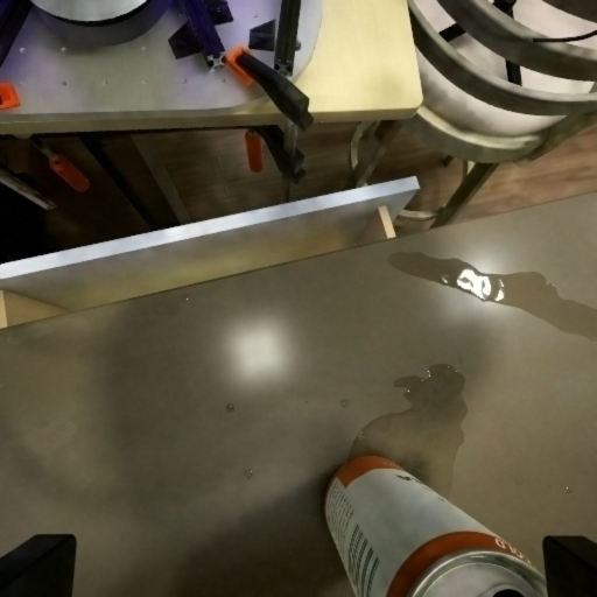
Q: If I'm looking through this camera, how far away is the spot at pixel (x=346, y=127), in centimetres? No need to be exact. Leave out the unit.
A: 135
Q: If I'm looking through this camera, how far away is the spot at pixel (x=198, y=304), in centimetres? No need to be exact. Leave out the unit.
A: 25
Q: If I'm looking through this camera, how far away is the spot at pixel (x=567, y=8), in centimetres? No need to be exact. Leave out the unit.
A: 40
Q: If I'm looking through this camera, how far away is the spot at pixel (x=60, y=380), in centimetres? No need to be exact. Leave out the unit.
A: 24
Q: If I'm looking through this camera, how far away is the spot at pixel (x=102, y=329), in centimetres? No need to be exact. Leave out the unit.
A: 25
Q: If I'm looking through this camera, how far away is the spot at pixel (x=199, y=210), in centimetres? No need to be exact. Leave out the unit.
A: 124
